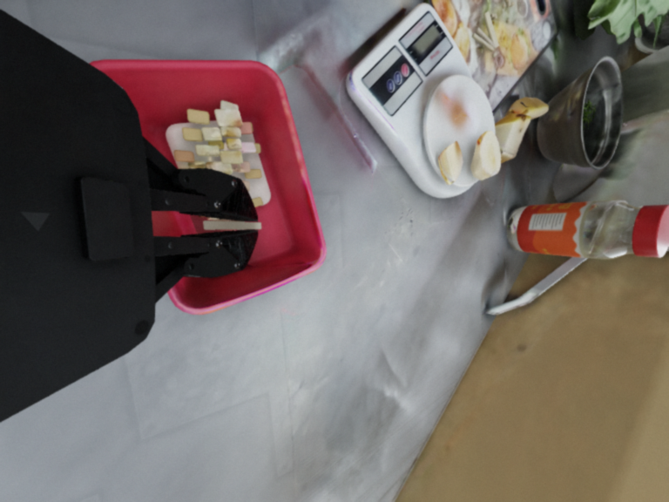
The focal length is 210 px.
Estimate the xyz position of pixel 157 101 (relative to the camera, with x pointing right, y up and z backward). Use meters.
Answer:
(-0.144, 0.121, -0.175)

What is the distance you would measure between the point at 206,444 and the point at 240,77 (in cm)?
37.6

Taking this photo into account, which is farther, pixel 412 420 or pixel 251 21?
pixel 412 420

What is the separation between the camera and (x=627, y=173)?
0.420 meters

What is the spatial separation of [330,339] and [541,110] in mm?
537

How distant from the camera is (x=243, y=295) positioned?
0.611ft

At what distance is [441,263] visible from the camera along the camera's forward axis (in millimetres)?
374

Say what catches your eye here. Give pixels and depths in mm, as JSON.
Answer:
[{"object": "white digital kitchen scale", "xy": [442, 103], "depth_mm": 286}, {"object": "apple wedge", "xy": [449, 166], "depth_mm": 280}, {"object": "clear container", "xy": [527, 228], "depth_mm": 402}]

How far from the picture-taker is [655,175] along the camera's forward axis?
39.4 cm

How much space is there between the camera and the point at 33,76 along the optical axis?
0.045 m

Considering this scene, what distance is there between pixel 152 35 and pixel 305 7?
0.162 meters

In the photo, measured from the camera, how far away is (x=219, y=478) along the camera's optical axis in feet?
0.836

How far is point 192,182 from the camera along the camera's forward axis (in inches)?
4.22

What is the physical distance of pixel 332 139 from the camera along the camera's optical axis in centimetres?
27.1

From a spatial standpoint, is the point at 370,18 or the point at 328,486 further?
the point at 328,486

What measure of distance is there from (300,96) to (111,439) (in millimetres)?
406

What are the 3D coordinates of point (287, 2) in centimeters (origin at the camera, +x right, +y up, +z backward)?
(-5.1, 27.1, -23.4)

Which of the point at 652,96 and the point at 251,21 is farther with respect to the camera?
the point at 652,96
